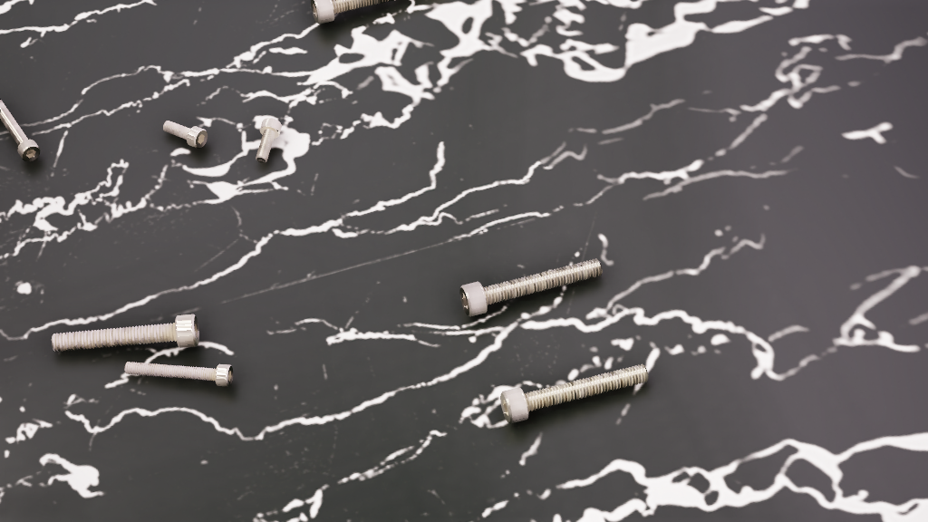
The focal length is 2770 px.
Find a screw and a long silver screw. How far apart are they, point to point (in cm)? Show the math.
Screw: at (225, 376), depth ~ 86.1 cm
Long silver screw: at (478, 299), depth ~ 87.5 cm
Difference in the image plane ~ 8.2 cm
Depth difference = 87.5 - 86.1 = 1.4 cm
Distance = sqrt(difference in the image plane**2 + depth difference**2) = sqrt(8.2**2 + 1.4**2) = 8.3 cm
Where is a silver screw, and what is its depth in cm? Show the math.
Pixel: (515, 411)
Opposite edges: (502, 408), (647, 370)
Size in the image = sqrt((647 - 502)**2 + (408 - 370)**2) = 150 px
Physical size ~ 4.6 cm
Depth = focal length * physical size / size in the image = 2770 * 4.6 / 150 = 84.9 cm
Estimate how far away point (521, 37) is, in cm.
96.9
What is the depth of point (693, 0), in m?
0.978
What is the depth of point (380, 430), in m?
0.851
